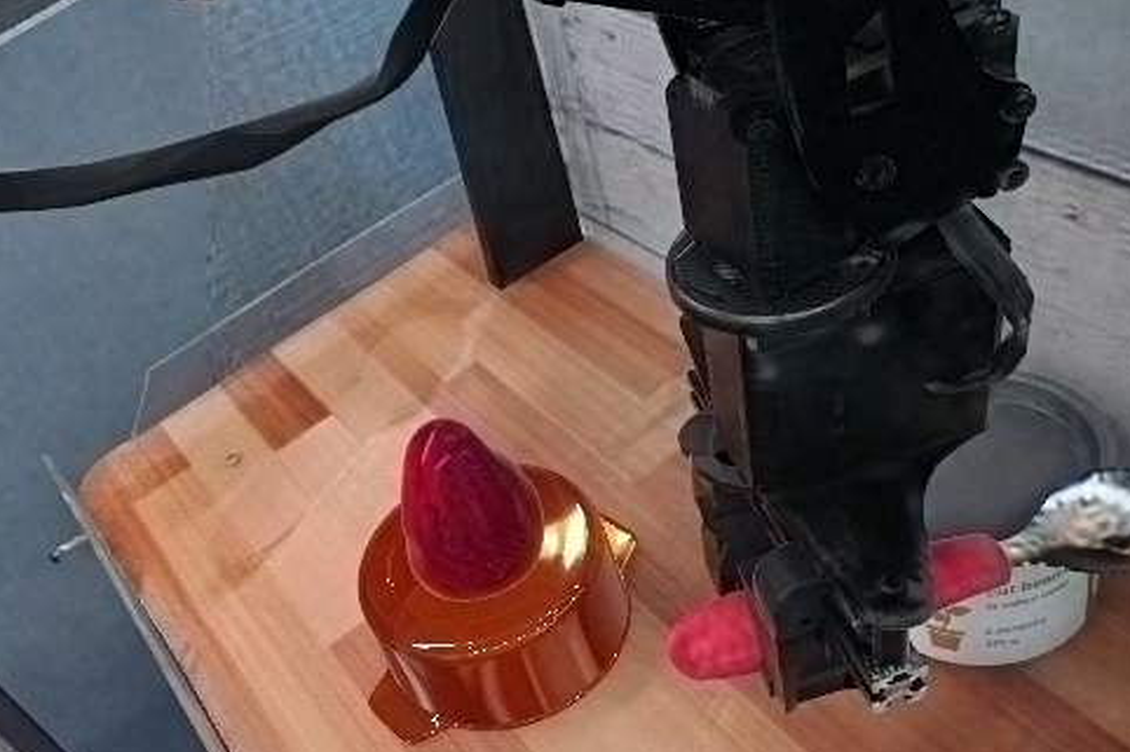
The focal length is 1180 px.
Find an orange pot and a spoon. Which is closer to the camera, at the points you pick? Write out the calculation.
Orange pot: at (573, 638), depth ≈ 34.5 cm
Spoon: at (1117, 500), depth ≈ 27.6 cm
Compare the depths: 27.6 < 34.5
Closer to the camera: spoon
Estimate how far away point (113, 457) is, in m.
0.518
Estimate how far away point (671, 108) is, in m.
0.189
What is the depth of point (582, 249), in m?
0.513
